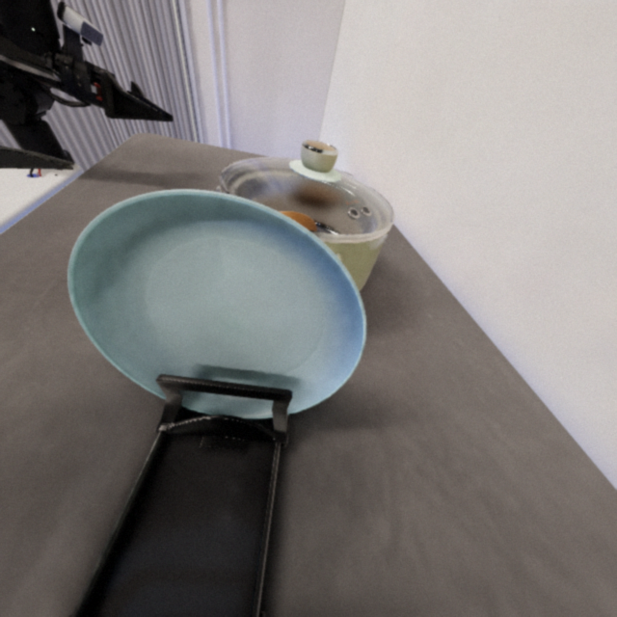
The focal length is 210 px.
The distance of the blue plate at (x=300, y=302) from the point at (x=306, y=263) is about 3.2 cm.
A string stretched from the black plate rack at (x=201, y=526) to the point at (x=498, y=366) would measure 42.8 cm.
Seen from the camera, of the point at (x=593, y=512) and the blue plate at (x=300, y=302) the further one is the point at (x=593, y=512).
